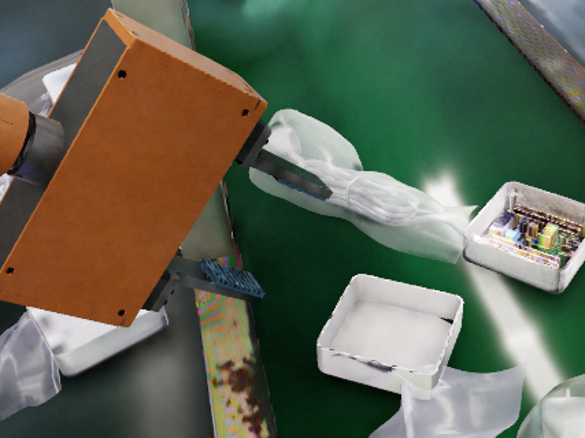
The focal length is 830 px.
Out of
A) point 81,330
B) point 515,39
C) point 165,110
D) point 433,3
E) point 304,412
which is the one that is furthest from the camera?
point 433,3

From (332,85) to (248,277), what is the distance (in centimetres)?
47.2

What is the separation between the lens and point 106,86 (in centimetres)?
40.1

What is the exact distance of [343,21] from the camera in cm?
110.0

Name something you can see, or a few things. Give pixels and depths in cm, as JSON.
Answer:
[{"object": "white case", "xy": [367, 316], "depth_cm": 67.2}]

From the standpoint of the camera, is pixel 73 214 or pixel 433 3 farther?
pixel 433 3

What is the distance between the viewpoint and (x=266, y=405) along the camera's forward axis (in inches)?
24.02

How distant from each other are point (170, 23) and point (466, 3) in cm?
61.0

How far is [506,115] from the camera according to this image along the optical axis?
883 millimetres

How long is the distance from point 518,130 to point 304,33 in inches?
13.76

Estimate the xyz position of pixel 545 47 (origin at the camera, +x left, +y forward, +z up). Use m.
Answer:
(-0.302, 0.977, 0.205)

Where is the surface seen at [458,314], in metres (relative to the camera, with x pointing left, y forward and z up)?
(-0.127, 0.632, -0.073)

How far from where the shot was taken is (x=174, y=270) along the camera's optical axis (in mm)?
497

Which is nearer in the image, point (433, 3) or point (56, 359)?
point (56, 359)

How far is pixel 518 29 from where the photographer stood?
1.019 meters

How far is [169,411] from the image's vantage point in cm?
61.8

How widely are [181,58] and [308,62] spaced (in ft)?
2.034

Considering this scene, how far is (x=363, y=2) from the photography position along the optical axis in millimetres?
1139
